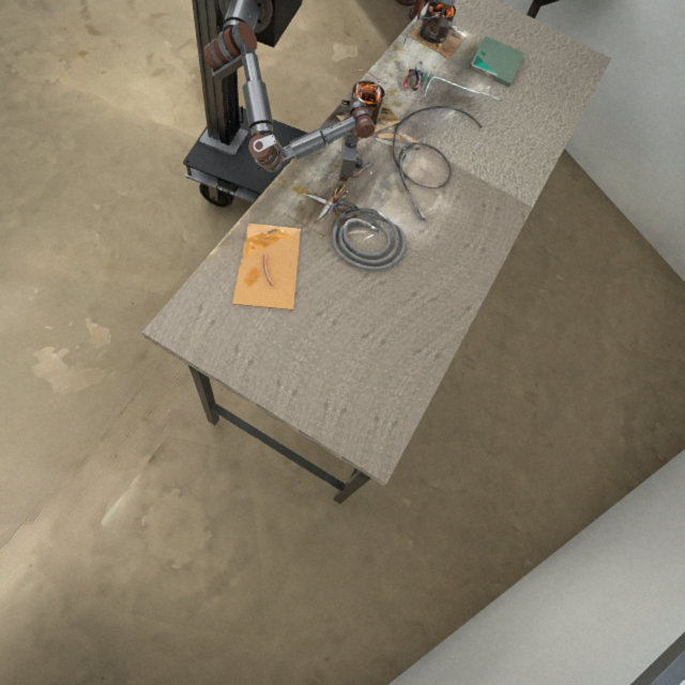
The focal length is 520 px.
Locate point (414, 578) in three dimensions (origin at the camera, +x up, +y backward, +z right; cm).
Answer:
(-103.3, -228.4, 31.6)

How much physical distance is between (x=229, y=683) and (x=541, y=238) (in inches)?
109.76

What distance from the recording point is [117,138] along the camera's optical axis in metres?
2.995

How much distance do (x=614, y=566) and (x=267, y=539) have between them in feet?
4.452

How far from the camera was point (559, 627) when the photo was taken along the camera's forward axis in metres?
1.659

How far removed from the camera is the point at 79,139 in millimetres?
2955

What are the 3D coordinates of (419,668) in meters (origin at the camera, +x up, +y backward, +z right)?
(-1.294, -2.072, 0.304)

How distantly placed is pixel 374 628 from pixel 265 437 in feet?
3.027

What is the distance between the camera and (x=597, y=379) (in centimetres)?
281.6

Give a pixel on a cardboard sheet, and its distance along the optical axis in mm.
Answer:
(280, 249), 1742 mm

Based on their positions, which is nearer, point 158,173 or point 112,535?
point 112,535

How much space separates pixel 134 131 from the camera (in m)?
3.034

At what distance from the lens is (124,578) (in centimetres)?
212.6

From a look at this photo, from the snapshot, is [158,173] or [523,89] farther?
[158,173]

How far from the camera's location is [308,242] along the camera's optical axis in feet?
5.825

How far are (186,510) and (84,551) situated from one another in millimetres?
426

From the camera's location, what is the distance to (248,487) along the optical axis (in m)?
2.337

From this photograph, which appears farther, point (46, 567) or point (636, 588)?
point (46, 567)
